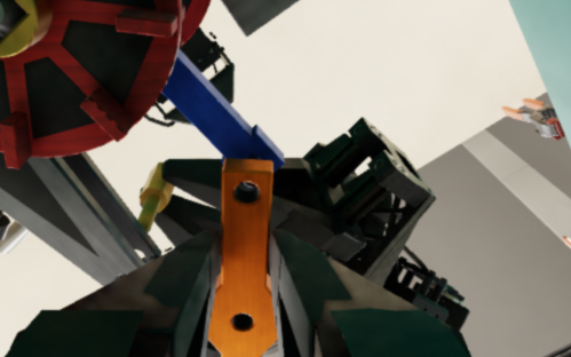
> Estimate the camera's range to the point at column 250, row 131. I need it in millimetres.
It's 164 millimetres away.
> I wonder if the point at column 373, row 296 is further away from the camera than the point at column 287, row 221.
no
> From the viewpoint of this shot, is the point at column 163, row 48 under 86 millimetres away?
no
